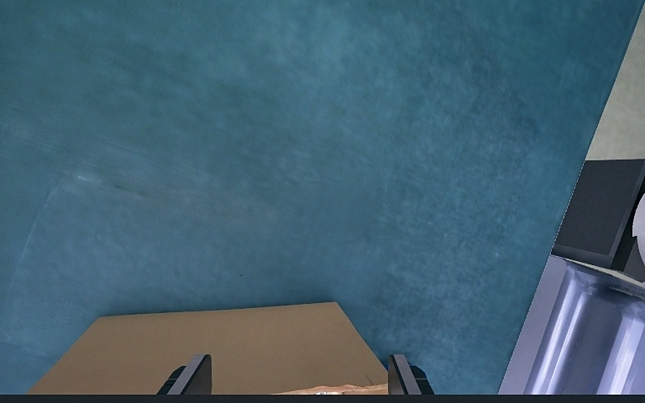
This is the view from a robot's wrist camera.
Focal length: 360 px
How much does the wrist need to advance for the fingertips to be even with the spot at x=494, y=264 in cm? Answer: Approximately 25.8 centimeters
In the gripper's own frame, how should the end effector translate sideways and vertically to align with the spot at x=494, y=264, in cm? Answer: Right by 21.8 centimeters; down by 1.6 centimeters
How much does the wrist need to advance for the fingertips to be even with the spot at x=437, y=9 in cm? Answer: Approximately 23.7 centimeters
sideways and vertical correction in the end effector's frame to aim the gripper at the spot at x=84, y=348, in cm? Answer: Left by 16.6 centimeters; down by 3.5 centimeters
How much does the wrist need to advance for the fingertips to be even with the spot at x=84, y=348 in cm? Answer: Approximately 8.7 centimeters
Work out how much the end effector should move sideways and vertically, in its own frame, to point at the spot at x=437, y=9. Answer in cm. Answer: Right by 13.6 centimeters; up by 27.1 centimeters
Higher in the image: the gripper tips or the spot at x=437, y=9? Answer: The spot at x=437, y=9
